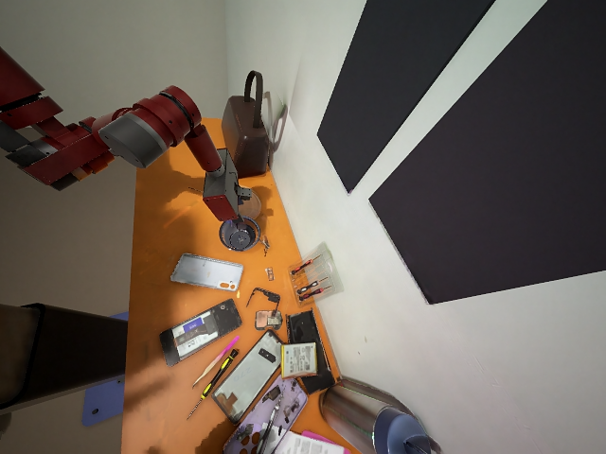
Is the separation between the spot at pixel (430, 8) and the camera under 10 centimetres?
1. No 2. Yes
1
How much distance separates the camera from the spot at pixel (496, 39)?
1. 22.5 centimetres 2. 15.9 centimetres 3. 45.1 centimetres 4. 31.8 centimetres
2
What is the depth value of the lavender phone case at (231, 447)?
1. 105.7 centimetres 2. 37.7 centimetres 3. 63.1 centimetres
2
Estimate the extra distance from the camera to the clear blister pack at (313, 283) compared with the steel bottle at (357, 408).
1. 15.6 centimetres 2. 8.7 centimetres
1
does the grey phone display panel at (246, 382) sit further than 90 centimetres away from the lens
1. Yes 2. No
2
